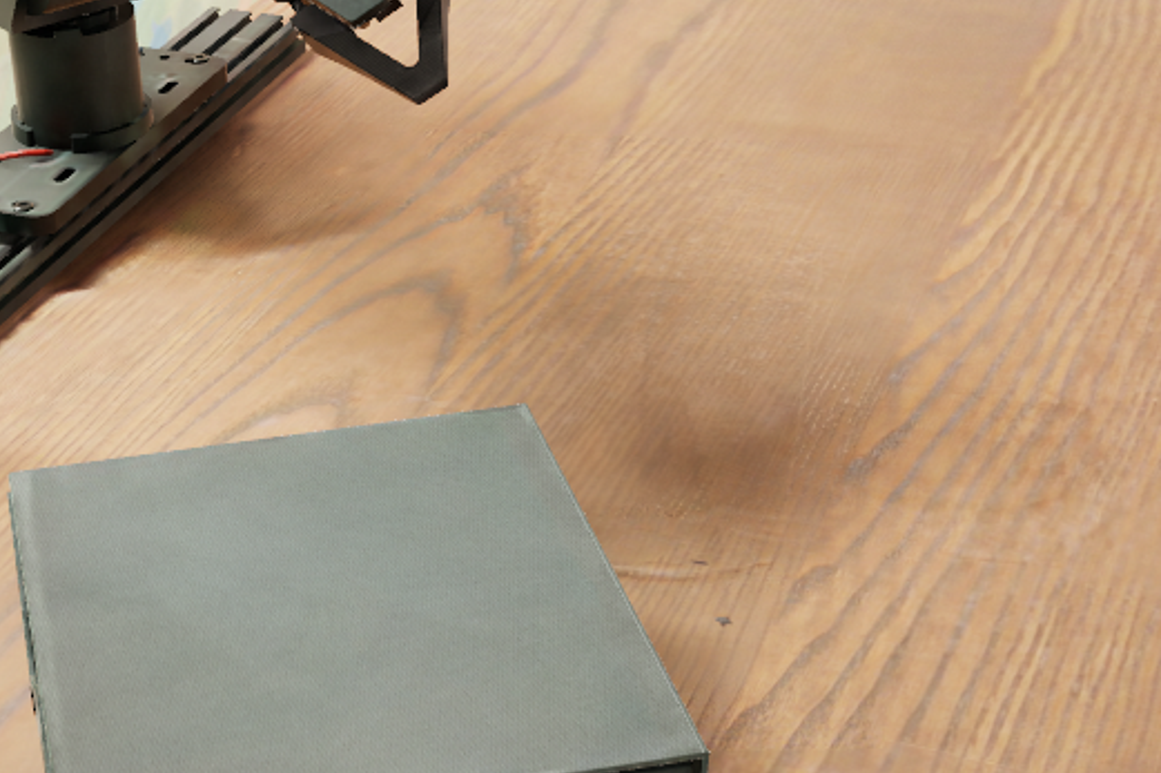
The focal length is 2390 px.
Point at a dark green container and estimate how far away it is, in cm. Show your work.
Pixel: (172, 685)
Edge pixels: (44, 770), (668, 676)
Size in the image = sqrt((668 - 44)^2 + (770 - 676)^2) = 631 px
True size: about 18.4 cm
Distance = focal length * true size / size in the image = 2390 * 18.4 / 631 = 69.7 cm
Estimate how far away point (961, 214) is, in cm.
113.5
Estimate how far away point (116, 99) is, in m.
1.148
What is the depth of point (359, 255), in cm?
112.8
